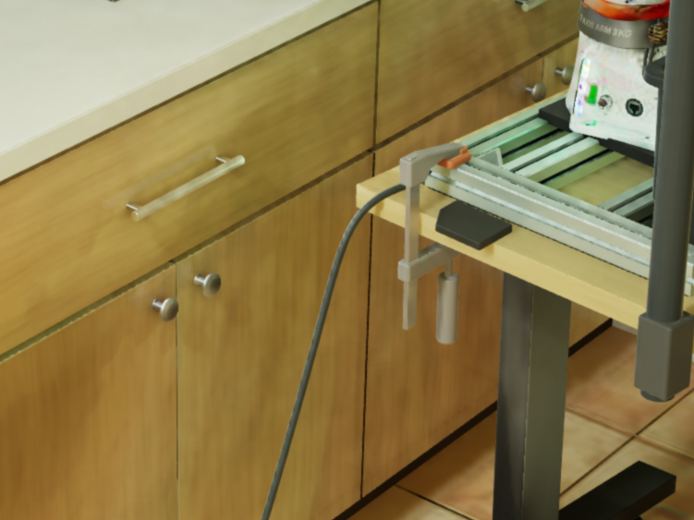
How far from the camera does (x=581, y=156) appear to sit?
282.4 centimetres

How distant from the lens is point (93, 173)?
2.67 metres

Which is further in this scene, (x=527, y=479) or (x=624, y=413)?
(x=624, y=413)

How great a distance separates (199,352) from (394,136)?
1.426ft

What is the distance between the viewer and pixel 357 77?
9.959ft

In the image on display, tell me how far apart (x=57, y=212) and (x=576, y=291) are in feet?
1.91

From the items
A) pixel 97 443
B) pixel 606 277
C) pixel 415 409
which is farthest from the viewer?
pixel 415 409

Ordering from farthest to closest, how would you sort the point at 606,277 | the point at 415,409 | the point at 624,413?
the point at 624,413, the point at 415,409, the point at 606,277

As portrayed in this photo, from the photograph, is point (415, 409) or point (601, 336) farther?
point (601, 336)

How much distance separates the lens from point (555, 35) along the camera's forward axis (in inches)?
134.59

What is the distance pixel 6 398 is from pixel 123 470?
27.3cm

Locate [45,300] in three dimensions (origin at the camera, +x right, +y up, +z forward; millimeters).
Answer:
(-340, -46, 2669)

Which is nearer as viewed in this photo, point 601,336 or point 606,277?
point 606,277

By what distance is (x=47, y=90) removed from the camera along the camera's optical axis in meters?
2.66

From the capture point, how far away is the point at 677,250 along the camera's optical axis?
8.017ft

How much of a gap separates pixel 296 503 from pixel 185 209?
59.4 centimetres

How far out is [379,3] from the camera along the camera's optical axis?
3.03 metres

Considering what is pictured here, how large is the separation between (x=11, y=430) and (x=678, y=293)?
776 millimetres

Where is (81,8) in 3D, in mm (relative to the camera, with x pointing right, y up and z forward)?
(-322, 305, 2871)

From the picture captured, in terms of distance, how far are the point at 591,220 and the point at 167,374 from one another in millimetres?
584

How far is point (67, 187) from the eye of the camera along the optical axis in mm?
2636

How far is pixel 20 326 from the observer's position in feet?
8.69

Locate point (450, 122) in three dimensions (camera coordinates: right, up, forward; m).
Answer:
(0.142, 0.189, 3.259)
